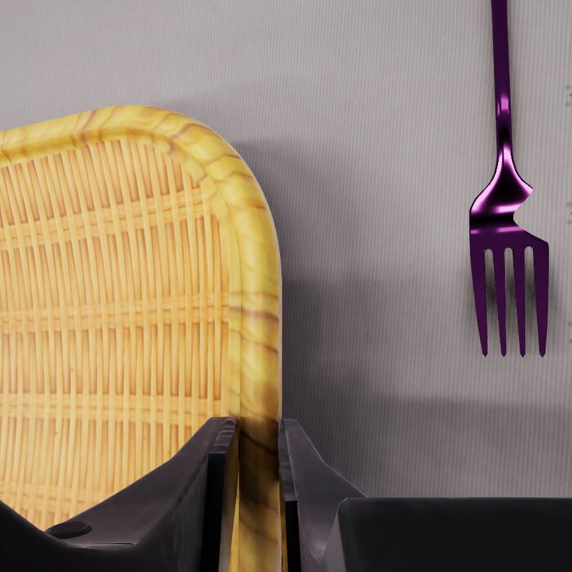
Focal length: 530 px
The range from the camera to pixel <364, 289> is 19.4 cm.
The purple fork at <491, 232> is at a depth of 17.7 cm.
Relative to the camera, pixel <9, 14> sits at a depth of 27.3 cm.
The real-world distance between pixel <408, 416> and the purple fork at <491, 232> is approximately 6.9 cm.
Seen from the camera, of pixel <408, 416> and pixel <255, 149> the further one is pixel <255, 149>.
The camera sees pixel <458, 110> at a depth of 18.5 cm.
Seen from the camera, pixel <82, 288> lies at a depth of 19.2 cm.
